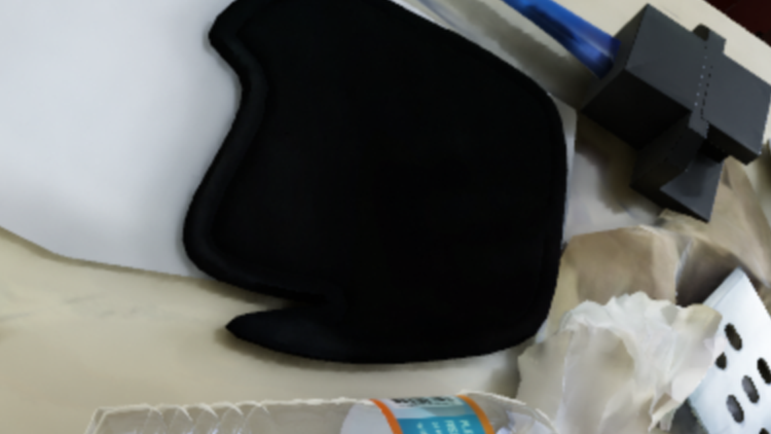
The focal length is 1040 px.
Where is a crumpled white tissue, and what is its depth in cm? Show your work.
Position in the image: (643, 376)
Opposite edges: (560, 315), (681, 403)
Span in the image = √((681 − 560)² + (403 − 315)²) = 150 px
True span ≈ 6.3 cm
Depth = focal length × true span ÷ span in the image = 1040 × 6.3 ÷ 150 = 43.7 cm
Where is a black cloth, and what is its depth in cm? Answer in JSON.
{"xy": [386, 106], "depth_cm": 46.7}
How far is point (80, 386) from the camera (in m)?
0.363
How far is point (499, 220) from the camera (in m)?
0.474
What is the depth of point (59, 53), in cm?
40.6
